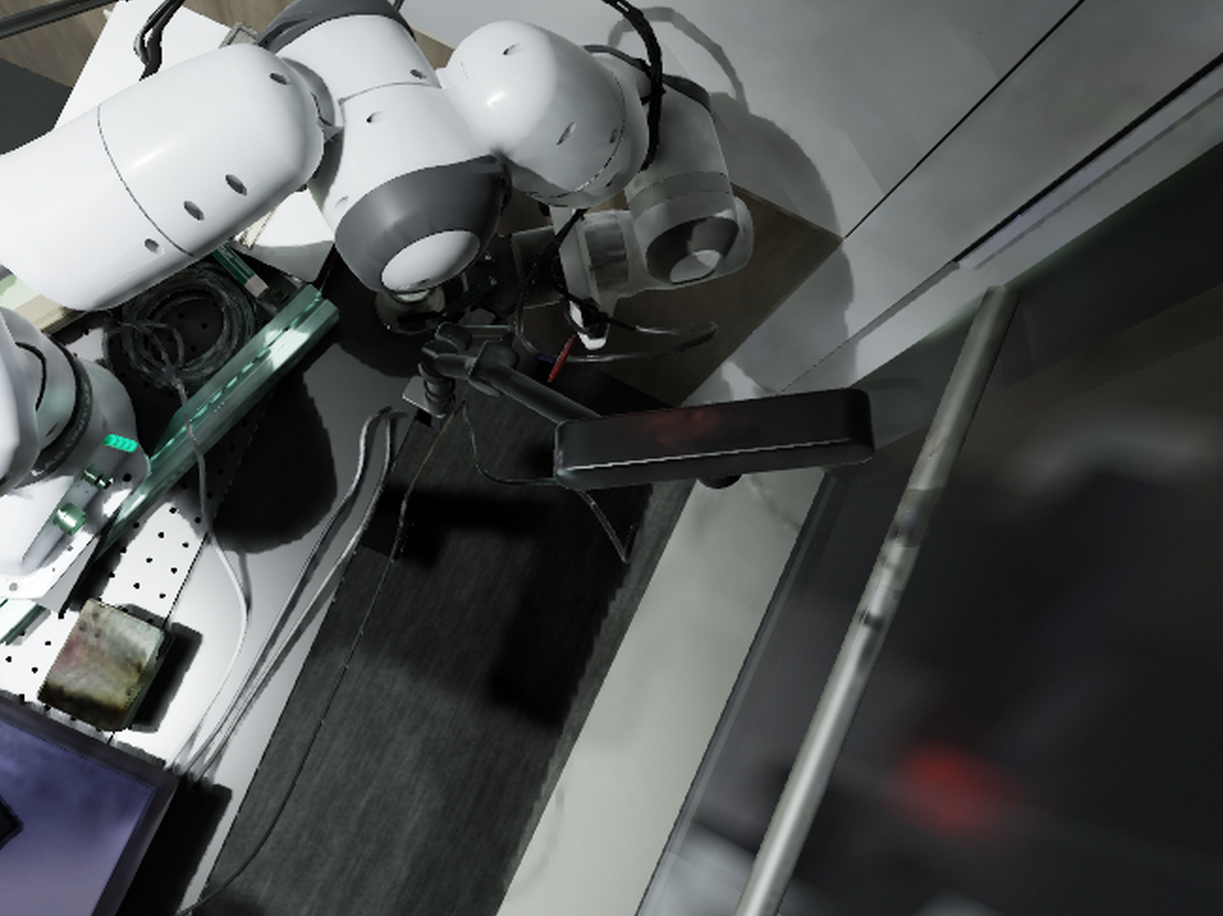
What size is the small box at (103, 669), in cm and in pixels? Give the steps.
Real size: about 9.7 cm
Edges: (78, 720), (131, 613)
Size in pixels = sqrt((131 - 78)^2 + (720 - 613)^2) = 119 px
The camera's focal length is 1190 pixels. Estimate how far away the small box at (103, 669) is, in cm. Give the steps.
Distance = focal length * real size / size in pixels = 1190 * 9.7 / 119 = 97.0 cm
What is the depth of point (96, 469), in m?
1.022
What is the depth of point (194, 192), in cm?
69.7
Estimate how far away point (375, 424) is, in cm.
118.1
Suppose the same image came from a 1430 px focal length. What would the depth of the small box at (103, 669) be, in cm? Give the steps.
Distance = focal length * real size / size in pixels = 1430 * 9.7 / 119 = 116.6 cm
